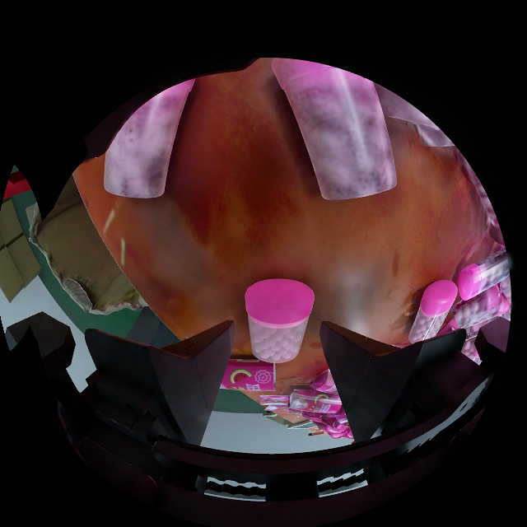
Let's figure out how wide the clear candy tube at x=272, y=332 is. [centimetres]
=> 3.4
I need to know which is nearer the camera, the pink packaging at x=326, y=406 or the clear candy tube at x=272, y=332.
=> clear candy tube
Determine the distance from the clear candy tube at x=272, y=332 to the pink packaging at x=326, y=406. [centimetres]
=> 17.9
